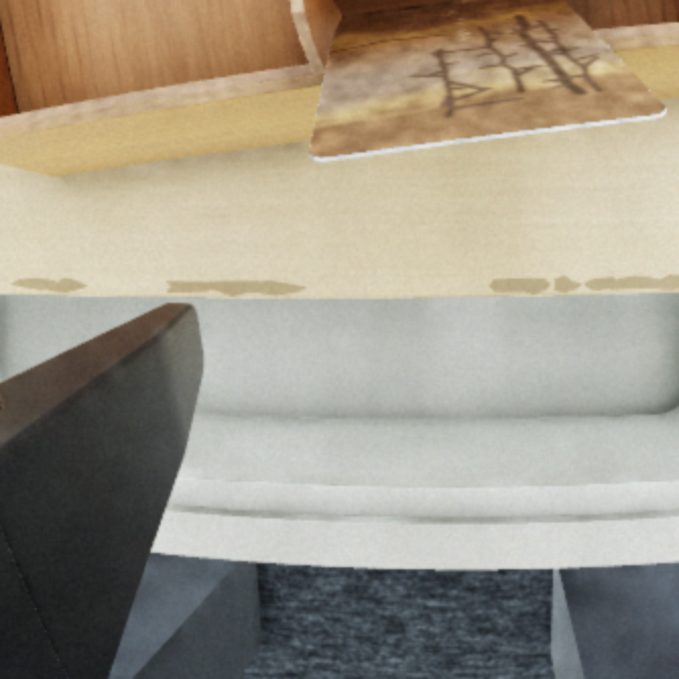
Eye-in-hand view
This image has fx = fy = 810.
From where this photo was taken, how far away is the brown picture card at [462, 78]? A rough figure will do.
I'd estimate 13 cm.
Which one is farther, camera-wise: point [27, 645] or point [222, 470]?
Point [222, 470], it's more distant.
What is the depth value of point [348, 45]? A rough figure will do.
16 cm, roughly.
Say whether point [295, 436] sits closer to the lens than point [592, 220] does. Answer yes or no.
No
